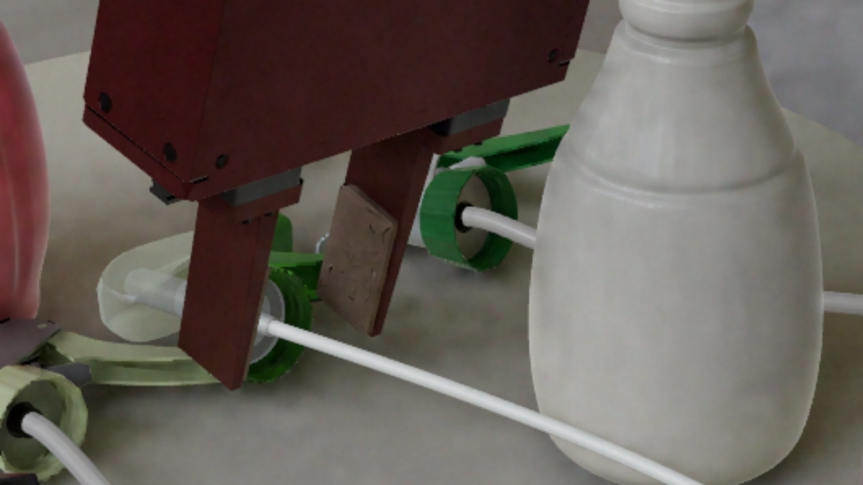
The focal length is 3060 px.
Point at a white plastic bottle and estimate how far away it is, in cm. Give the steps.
Pixel: (671, 161)
Endpoints: (534, 244), (820, 244)
Size in the image = 820 - 534 = 286 px
True size ≈ 7.5 cm
Depth = focal length · true size / size in the image = 3060 · 7.5 / 286 = 80.2 cm
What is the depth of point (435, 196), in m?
0.92
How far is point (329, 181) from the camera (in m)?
0.99
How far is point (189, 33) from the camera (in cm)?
74.1
